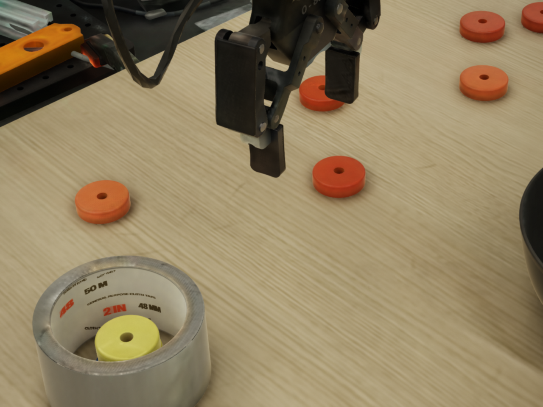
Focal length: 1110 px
The spirit level at (49, 38): more than 240 cm from the lens or not?
no
Quick one: the surface at (135, 100) nearer the lens than the surface at (494, 216)?
no
Give the depth of the orange disc at (345, 176) relative to the camera. Report lengths in centimeters. Leave out the unit.
75.8
